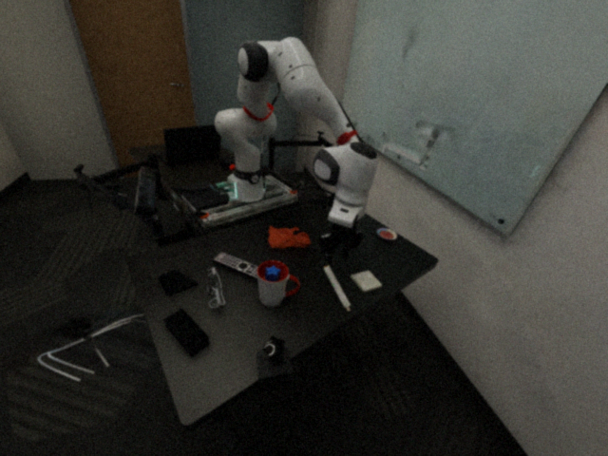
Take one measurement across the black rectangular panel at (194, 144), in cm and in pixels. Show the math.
True size ≈ 33.7 cm
Opposite edges: (165, 147), (221, 142)
Apparent size = √((221 - 165)² + (147 - 142)²) = 56 px
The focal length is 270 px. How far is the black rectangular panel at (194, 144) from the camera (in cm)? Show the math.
Distance from the camera = focal length × true size / apparent size = 270 × 33.7 / 56 = 162.5 cm
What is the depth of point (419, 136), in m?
1.567
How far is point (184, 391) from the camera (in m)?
0.587
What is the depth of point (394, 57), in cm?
171.2
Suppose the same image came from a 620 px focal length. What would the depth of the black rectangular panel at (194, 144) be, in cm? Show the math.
Distance from the camera = focal length × true size / apparent size = 620 × 33.7 / 56 = 373.1 cm
